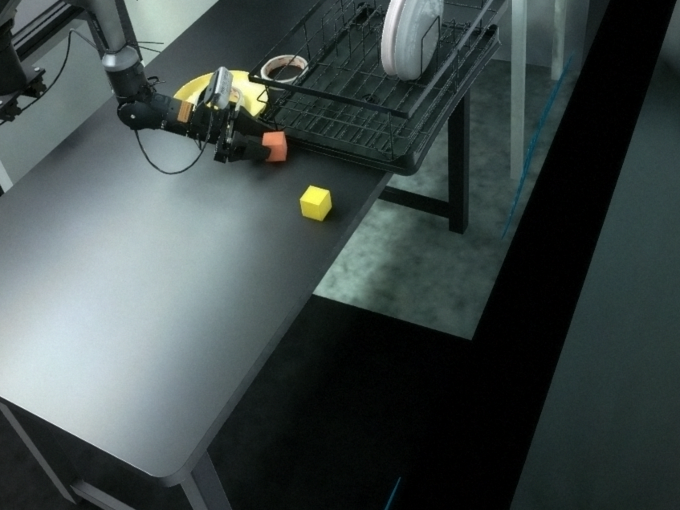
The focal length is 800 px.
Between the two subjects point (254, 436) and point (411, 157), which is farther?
point (254, 436)

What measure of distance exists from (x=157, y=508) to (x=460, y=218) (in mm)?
990

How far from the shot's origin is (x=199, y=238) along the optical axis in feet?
4.057

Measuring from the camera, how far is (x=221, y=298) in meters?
1.148

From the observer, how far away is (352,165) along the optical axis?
1.317m

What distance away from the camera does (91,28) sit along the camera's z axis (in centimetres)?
300.1

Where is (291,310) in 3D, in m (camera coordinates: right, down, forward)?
(-0.069, 0.077, 1.121)

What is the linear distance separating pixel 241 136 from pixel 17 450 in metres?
0.961

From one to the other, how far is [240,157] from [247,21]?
0.493 meters

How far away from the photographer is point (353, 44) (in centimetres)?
154.0

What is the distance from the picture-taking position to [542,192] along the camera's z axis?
2.143 m

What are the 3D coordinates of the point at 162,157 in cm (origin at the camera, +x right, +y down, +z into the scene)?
(-31.2, -17.1, 138.3)

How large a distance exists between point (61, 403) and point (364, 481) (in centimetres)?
76.4

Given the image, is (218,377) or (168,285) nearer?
(218,377)

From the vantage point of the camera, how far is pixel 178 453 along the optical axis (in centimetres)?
98.5

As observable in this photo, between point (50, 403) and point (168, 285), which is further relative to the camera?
point (168, 285)

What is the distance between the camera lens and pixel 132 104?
1.247 m
